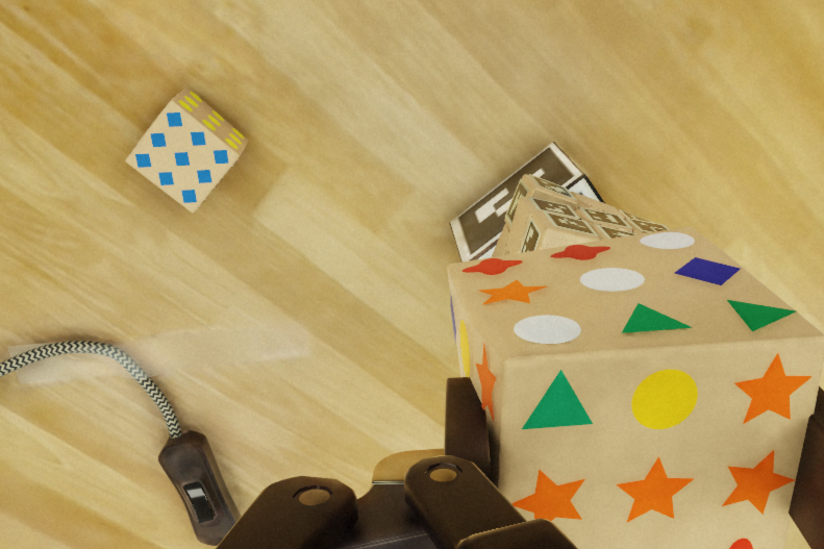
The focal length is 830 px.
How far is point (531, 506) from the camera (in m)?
0.15
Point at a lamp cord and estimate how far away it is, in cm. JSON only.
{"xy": [15, 360], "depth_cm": 35.2}
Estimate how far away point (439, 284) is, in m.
0.37
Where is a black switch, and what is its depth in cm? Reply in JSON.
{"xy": [189, 447], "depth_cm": 37.9}
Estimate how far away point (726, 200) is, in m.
0.37
